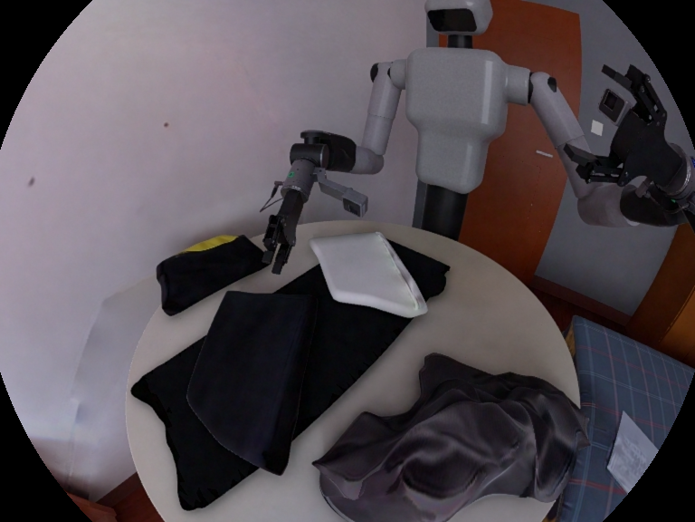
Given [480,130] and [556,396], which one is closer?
[556,396]

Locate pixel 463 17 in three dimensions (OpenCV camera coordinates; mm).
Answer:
(257, -537, 324)

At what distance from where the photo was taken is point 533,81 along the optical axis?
345 mm

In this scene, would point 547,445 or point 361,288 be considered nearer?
point 547,445

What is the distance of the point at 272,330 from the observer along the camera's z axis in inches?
13.40

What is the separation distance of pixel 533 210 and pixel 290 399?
73.20 inches

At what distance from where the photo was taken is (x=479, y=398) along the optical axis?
0.705 feet

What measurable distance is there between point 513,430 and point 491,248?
1.85 meters

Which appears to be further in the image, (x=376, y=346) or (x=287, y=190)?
(x=287, y=190)

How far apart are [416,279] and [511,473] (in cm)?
38.0

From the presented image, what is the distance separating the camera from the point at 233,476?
184 mm

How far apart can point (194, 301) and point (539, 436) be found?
0.56 m

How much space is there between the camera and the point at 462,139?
51.3 centimetres

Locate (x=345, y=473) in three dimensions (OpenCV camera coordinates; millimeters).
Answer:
(-2, 203, 181)

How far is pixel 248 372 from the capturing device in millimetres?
279

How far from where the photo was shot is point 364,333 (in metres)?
0.37

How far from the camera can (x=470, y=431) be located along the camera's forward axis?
159mm

